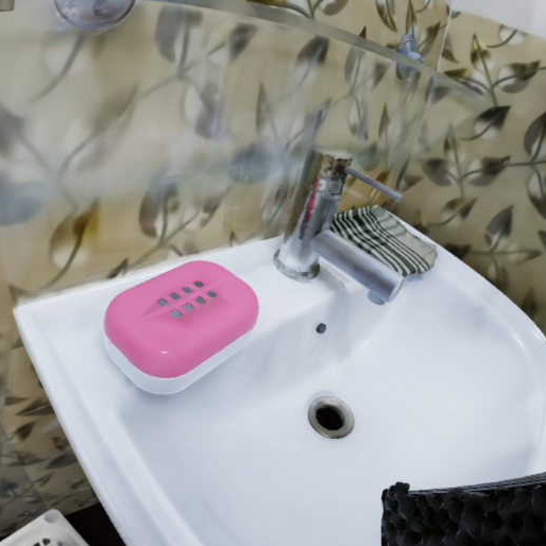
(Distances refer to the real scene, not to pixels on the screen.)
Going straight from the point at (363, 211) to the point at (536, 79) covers 33.5 centimeters.
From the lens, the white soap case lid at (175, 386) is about 24.1 centimeters away.
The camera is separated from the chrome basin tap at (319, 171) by 33.9 centimeters.
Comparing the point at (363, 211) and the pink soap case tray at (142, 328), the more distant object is the point at (363, 211).
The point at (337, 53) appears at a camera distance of 34.9 centimeters.
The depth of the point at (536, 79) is 40.3 centimeters.
